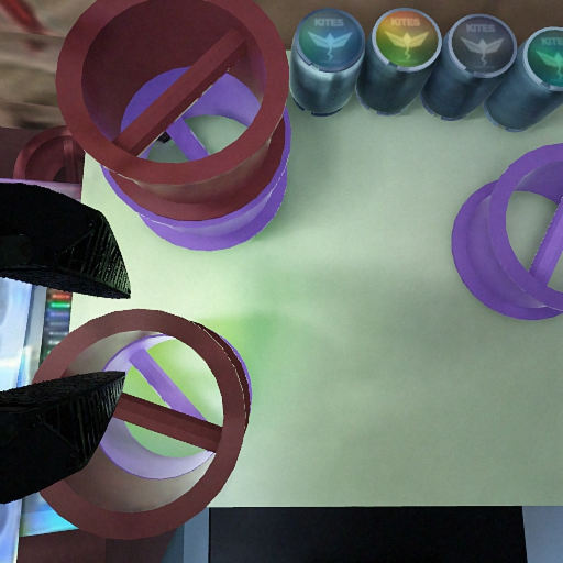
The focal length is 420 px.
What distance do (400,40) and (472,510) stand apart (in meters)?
0.797

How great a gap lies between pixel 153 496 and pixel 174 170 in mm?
183

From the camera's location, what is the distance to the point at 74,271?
136 mm

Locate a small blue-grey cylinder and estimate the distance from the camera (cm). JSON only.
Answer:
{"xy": [326, 86], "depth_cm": 33.1}

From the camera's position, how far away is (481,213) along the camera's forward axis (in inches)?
13.35

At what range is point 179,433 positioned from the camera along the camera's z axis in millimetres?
231

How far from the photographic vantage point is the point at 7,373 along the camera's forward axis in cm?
35.0

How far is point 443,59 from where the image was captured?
0.330 meters

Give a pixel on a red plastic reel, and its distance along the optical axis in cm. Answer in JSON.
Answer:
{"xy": [198, 30], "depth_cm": 26.9}

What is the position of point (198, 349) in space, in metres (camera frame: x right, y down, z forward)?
(-0.046, 0.037, 0.229)

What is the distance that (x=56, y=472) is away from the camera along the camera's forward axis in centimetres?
12.8

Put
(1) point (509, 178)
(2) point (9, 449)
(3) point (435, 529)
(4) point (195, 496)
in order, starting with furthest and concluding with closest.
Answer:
(3) point (435, 529) > (1) point (509, 178) > (4) point (195, 496) > (2) point (9, 449)

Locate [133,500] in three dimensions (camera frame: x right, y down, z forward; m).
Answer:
(-0.082, 0.122, 0.231)

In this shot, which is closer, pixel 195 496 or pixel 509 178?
pixel 195 496

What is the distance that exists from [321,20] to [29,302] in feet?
1.102

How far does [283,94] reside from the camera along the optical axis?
0.767ft

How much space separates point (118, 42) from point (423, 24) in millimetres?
229

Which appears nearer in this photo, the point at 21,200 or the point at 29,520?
the point at 21,200

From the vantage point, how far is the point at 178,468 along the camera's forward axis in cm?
29.2
